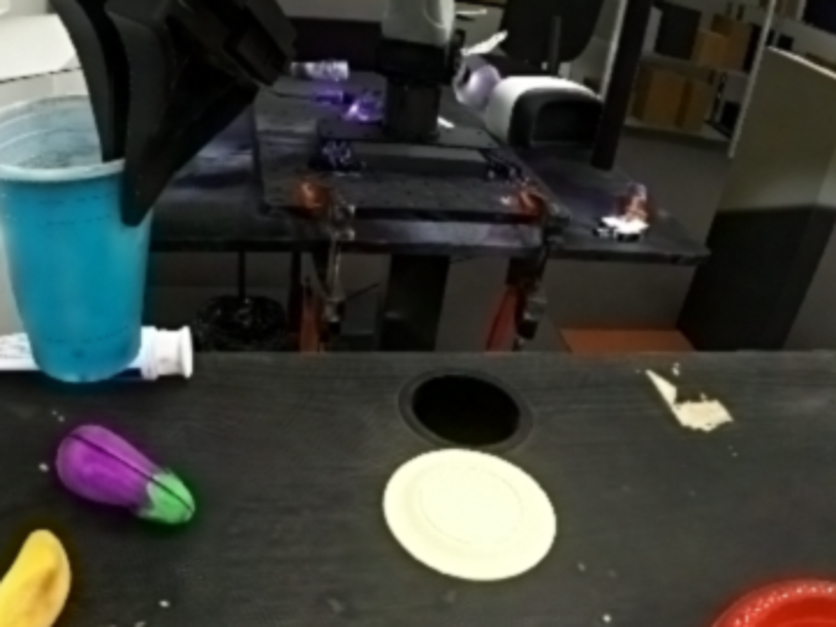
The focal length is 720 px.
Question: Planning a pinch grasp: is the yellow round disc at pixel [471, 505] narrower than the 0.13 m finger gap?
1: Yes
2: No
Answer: 1

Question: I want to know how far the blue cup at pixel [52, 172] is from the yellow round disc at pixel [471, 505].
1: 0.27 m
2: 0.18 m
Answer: 1

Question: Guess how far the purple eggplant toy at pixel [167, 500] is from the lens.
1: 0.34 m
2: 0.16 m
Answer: 1

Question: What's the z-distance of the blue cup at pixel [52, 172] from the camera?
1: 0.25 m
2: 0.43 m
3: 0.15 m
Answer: 1

